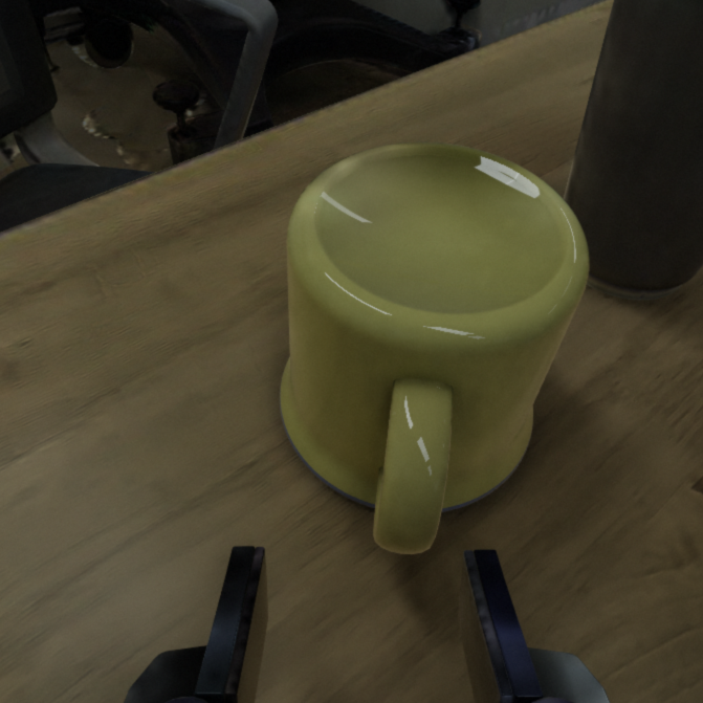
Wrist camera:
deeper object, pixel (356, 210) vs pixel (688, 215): Pixel (688, 215).
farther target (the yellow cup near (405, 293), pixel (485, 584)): The yellow cup near (405, 293).
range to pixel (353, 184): 183 millimeters.
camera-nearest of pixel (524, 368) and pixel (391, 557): Pixel (524, 368).
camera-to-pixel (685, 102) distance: 201 millimeters.
